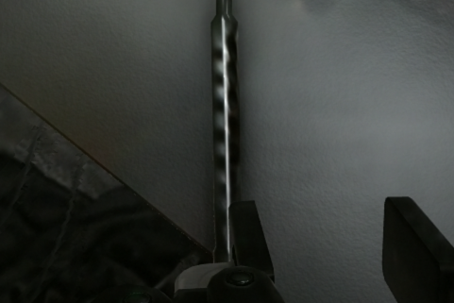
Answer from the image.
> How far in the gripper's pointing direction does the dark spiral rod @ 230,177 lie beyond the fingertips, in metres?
The remaining forward travel before the fingers are even with the dark spiral rod @ 230,177 is 0.069 m.
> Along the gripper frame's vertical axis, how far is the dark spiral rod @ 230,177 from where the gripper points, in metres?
The TCP, moving up or down in the tool frame to center on the dark spiral rod @ 230,177, needs to go 0.010 m down.
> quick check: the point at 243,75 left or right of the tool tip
The side of the gripper that the point at 243,75 is on is the left.
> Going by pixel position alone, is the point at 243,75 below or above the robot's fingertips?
In the photo, the point at 243,75 is above the robot's fingertips.
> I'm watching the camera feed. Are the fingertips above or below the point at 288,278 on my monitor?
The fingertips appear above the point at 288,278 in the photo.
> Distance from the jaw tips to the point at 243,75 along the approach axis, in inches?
Along the gripper's pointing direction, the point at 243,75 lies ahead of the fingertips by 3.5 in.
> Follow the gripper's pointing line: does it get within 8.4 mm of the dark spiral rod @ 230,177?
No.
